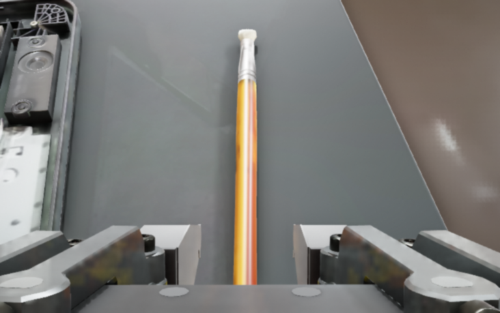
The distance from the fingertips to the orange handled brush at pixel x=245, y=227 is 2.2 cm.
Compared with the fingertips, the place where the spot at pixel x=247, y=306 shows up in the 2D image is lower.
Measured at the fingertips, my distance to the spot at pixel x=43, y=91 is 12.3 cm.
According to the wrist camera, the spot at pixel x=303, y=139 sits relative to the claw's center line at 2.9 cm up.
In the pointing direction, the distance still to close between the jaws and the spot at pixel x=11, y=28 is 10.7 cm.
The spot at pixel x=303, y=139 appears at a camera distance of 24.0 cm.
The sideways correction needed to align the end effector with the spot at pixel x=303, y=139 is 2.5 cm to the right.
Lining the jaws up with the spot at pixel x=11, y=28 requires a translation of 12.2 cm to the left and 8.5 cm up.
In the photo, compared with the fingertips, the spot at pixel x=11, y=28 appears higher.
